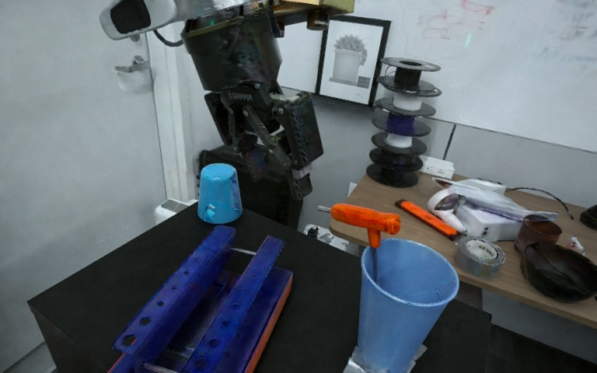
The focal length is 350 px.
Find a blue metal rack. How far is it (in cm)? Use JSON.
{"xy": [204, 305], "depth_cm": 43.5}
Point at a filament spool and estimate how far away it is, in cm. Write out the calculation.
Location: (414, 144)
Opposite edges: (370, 138), (425, 144)
Apparent size = sqrt((425 - 370)^2 + (144 - 138)^2) = 55 px
Actual size: about 20.2 cm
Depth = focal length * actual size / apparent size = 350 * 20.2 / 55 = 128.5 cm
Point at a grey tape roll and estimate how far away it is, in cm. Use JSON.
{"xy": [490, 260], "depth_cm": 86.7}
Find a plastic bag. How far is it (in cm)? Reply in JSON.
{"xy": [515, 212], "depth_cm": 101.2}
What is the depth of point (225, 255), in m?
0.44
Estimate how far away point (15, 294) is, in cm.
123.0
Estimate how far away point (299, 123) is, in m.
0.28
